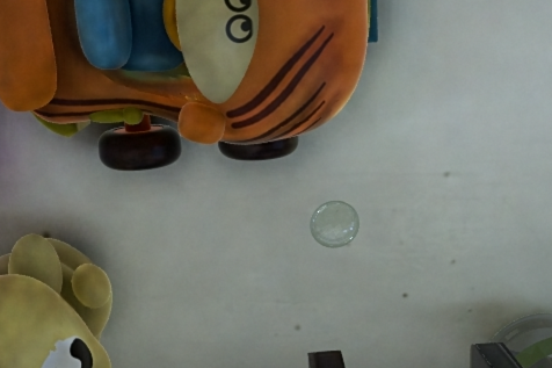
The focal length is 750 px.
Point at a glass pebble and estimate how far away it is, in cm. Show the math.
Location: (334, 223)
Edges: (309, 224), (359, 224)
Span in the image = 359 - 309 = 50 px
True span ≈ 1.9 cm
Distance = focal length · true span / span in the image = 750 · 1.9 / 50 = 28.5 cm
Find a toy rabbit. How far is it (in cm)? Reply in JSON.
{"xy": [21, 350], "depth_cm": 21.0}
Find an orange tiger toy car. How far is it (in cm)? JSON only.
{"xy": [269, 49], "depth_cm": 21.8}
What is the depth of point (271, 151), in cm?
25.9
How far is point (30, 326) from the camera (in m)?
0.214
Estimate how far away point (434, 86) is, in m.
0.283
